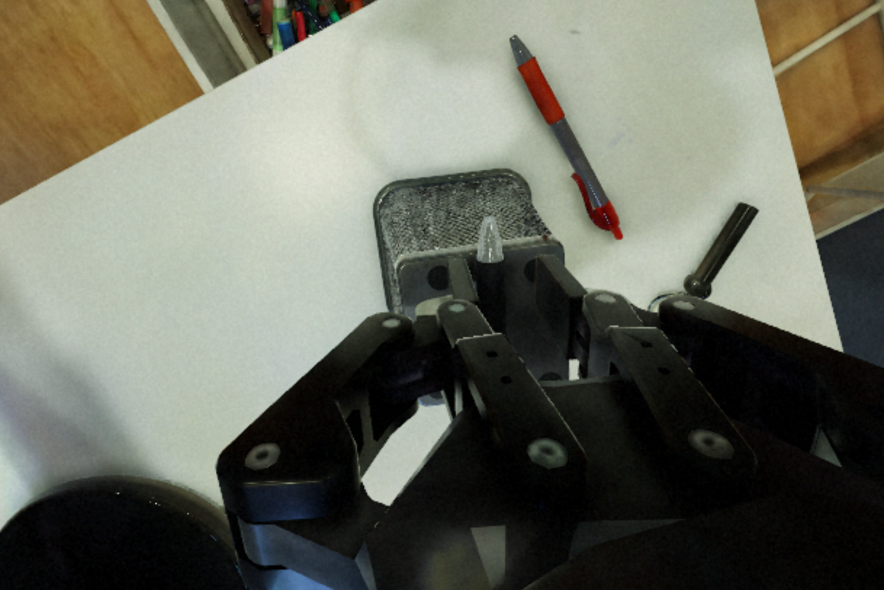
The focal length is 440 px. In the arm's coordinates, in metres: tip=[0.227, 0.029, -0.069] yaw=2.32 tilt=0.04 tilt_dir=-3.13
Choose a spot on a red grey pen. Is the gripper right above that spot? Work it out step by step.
Red grey pen: pixel (582, 166)
Going straight down, the gripper lands at: (496, 277)
Offset right in the image ≈ 0.075 m
Offset up in the image ≈ 0.027 m
Image right, in the arm's axes = (cos(yaw), sin(yaw)) = (cos(2.32), sin(2.32)) = (-0.681, 0.732)
Image up, in the arm's axes = (-sin(yaw), cos(yaw)) = (-0.732, -0.681)
Move = offset right × image right + offset up × image up = 0.075 × (-0.681, 0.732) + 0.027 × (-0.732, -0.681) = (-0.071, 0.037) m
Goal = tip + move = (0.227, 0.029) + (-0.071, 0.037) = (0.156, 0.066) m
Length of the move = √((-0.071)² + 0.037²) = 0.080 m
Lined up (within 0.02 m)? 0.080 ≥ 0.02, so no
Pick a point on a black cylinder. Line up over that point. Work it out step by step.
Black cylinder: pixel (727, 244)
Going straight down, the gripper lands at: (496, 277)
Offset right in the image ≈ 0.172 m
Offset up in the image ≈ -0.029 m (measured parallel to the ground, though from here the point appears above the landing spot)
Image right, in the arm's axes = (cos(yaw), sin(yaw)) = (cos(2.32), sin(2.32)) = (-0.681, 0.732)
Image up, in the arm's axes = (-sin(yaw), cos(yaw)) = (-0.732, -0.681)
Move = offset right × image right + offset up × image up = 0.172 × (-0.681, 0.732) + (-0.029) × (-0.732, -0.681) = (-0.096, 0.146) m
Goal = tip + move = (0.227, 0.029) + (-0.096, 0.146) = (0.131, 0.175) m
Length of the move = √((-0.096)² + 0.146²) = 0.175 m
Lined up before the move (within 0.02 m)? 0.175 ≥ 0.02, so no
